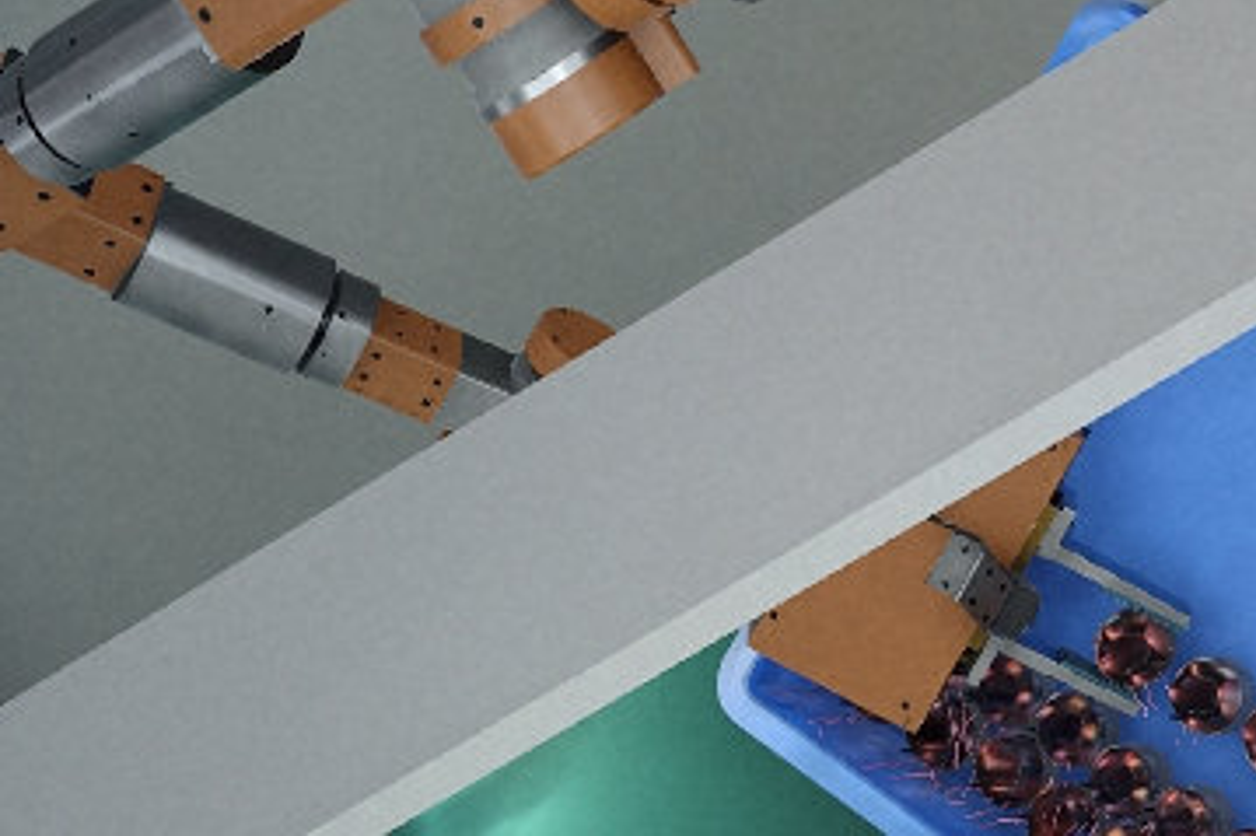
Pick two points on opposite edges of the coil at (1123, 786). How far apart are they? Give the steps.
Physical size ≈ 3.9 cm
Edge pixels: (1102, 814), (1154, 747)
Size in pixels = √((1154 − 1102)² + (814 − 747)²) = 85 px
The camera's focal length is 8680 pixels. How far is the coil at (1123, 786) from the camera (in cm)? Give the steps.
Depth = focal length × physical size / size in pixels = 8680 × 3.9 / 85 = 398.3 cm
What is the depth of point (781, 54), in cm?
496.0
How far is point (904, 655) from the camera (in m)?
3.918
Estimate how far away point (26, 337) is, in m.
5.188
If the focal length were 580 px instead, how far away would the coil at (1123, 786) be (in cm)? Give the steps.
Depth = focal length × physical size / size in pixels = 580 × 3.9 / 85 = 26.6 cm
